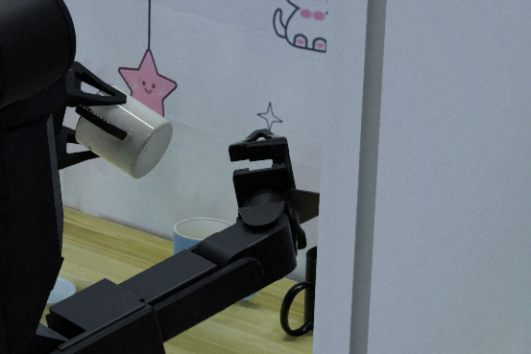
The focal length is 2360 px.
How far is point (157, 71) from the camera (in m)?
3.21
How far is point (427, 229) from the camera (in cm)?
244.7
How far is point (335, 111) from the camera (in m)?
2.27
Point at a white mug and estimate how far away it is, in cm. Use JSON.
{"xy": [138, 151], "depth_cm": 291.8}
